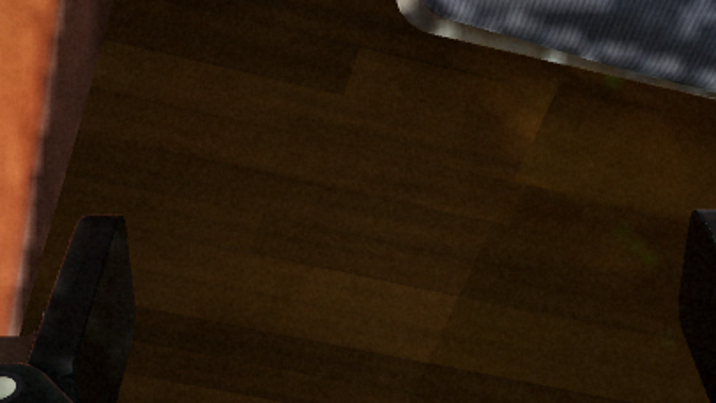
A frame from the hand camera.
3D distance between the spot at <545, 243> and the spot at <457, 211> (m) = 0.1
3D distance between the spot at <508, 266> and the spot at <686, 357> (m) = 0.3
3D distance between the spot at <223, 184> and the spot at <306, 205> (m) = 0.1
depth to the spot at <306, 205> (m) = 1.2
the spot at <457, 211> camera distance (m) = 1.2
